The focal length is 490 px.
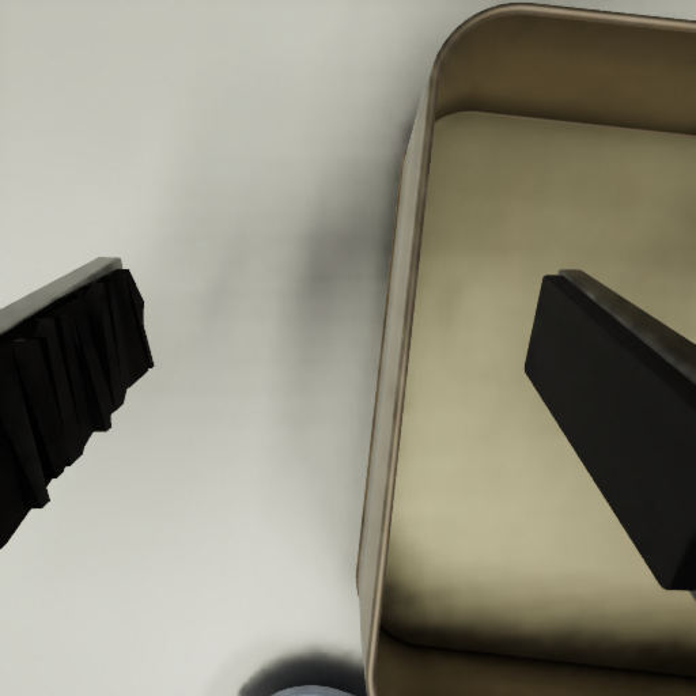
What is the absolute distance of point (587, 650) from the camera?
0.534 ft

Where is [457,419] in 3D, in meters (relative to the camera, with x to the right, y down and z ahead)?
(0.037, 0.024, 0.166)

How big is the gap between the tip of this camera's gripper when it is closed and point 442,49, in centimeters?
7.6

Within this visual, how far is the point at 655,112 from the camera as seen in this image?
0.158 meters

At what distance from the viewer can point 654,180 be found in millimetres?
168

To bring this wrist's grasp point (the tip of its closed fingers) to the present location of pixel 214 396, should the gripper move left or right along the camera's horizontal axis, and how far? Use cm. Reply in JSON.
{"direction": "left", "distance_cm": 4.5}

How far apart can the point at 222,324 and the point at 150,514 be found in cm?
7.0

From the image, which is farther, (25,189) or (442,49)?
(25,189)

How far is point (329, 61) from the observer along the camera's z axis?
0.174m

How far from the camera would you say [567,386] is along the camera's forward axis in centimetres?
7.3

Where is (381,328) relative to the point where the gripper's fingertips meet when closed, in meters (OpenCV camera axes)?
(0.013, -0.002, 0.082)

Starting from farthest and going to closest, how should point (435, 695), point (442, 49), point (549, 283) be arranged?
1. point (435, 695)
2. point (442, 49)
3. point (549, 283)

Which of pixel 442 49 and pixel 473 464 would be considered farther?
pixel 473 464

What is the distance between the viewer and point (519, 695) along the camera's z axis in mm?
144

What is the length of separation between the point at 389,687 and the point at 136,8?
0.234m

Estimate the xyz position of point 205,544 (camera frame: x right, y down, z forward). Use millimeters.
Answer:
(-49, 67, 168)

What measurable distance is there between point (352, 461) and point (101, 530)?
0.089 metres

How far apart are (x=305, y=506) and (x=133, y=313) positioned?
0.105 metres

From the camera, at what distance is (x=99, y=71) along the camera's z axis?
6.84 inches

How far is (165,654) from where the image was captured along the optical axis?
0.547 feet

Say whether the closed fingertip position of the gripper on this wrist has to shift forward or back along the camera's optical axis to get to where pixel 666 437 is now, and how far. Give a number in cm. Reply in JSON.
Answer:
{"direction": "back", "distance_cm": 3.8}

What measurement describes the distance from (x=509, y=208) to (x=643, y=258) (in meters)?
0.049

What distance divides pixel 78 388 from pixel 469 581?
14.3 centimetres

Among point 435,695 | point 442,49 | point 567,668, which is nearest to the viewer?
point 442,49

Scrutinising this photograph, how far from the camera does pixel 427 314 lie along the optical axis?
0.167 meters

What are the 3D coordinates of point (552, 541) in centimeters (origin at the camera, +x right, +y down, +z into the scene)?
(6.8, 6.5, 16.4)
